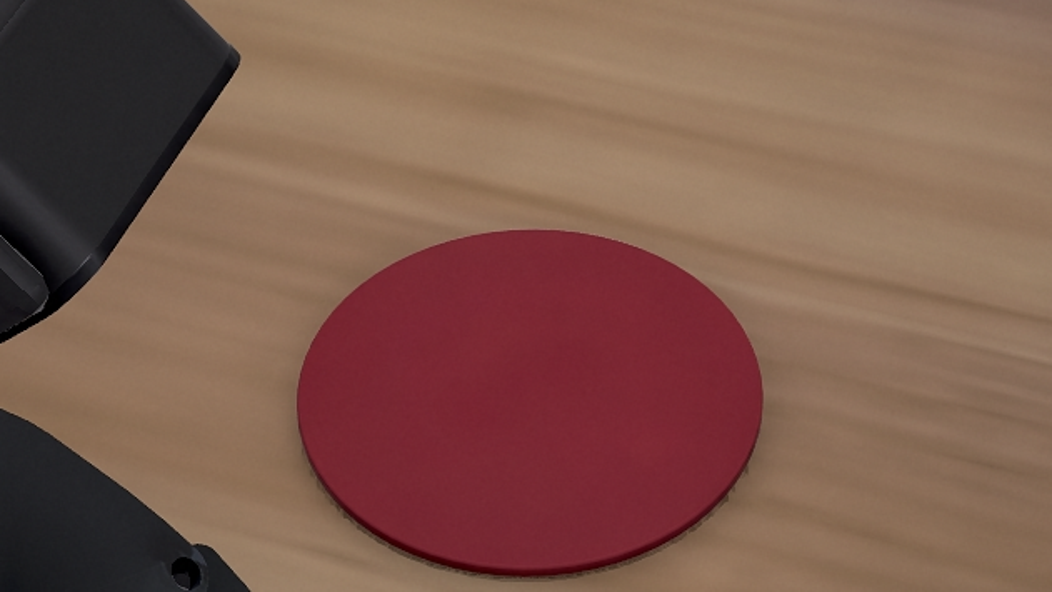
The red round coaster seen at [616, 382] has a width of 9.0 centimeters.
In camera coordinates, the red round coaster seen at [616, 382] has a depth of 67.6 centimeters.
